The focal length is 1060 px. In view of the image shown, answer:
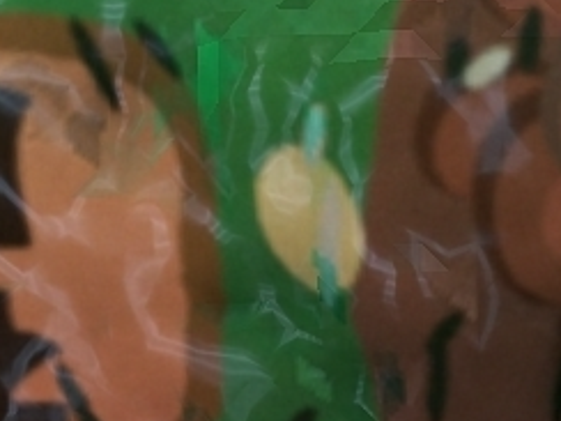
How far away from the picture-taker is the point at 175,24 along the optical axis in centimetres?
9.6

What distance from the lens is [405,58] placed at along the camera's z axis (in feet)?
0.296

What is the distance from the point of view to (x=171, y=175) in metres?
0.101

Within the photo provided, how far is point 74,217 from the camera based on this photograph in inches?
3.99

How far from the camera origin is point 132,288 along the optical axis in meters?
0.102

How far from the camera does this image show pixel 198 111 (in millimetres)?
98

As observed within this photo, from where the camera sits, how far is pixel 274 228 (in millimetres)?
99

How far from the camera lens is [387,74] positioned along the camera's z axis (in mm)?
91
